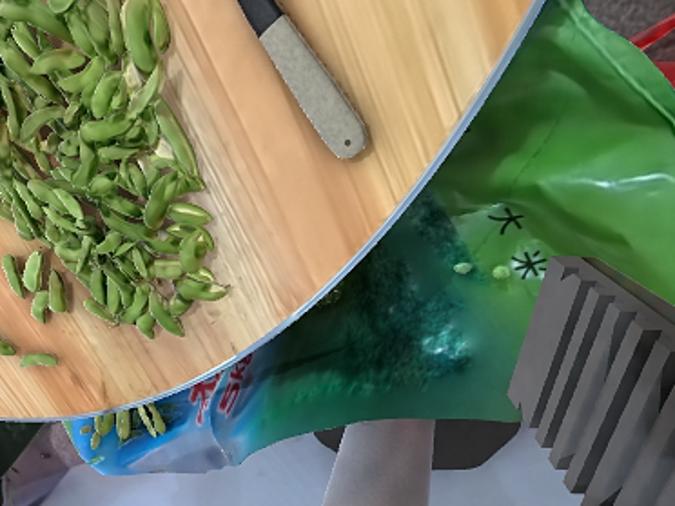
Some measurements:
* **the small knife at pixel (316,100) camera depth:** 0.29 metres
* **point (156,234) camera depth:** 0.33 metres
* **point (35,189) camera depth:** 0.32 metres
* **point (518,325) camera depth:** 0.49 metres
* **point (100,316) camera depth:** 0.38 metres
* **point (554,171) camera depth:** 0.37 metres
